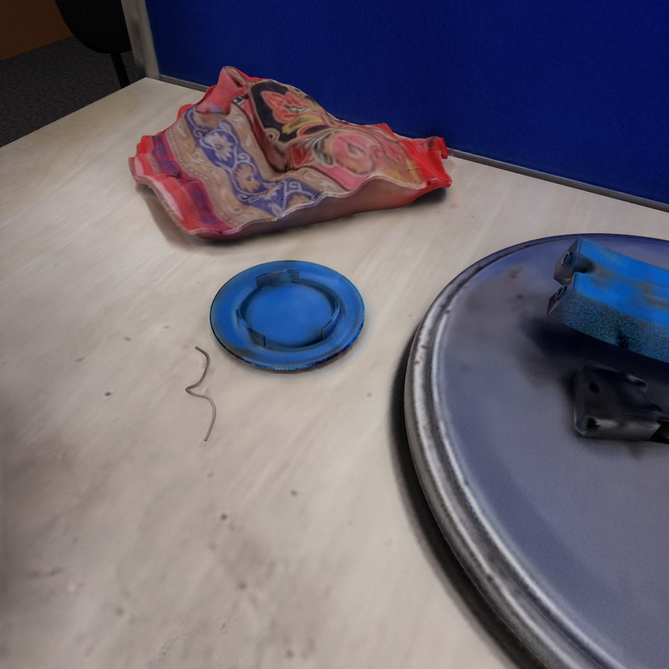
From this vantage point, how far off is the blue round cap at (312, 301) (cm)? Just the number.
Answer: 20.9
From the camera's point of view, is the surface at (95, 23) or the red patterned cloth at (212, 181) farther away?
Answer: surface at (95, 23)
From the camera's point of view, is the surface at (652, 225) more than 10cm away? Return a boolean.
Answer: True
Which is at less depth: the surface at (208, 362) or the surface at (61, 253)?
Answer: surface at (208, 362)
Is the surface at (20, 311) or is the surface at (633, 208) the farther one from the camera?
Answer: surface at (633, 208)
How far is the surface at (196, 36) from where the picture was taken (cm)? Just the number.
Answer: 33.3
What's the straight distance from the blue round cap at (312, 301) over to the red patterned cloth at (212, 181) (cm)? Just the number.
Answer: 7.8
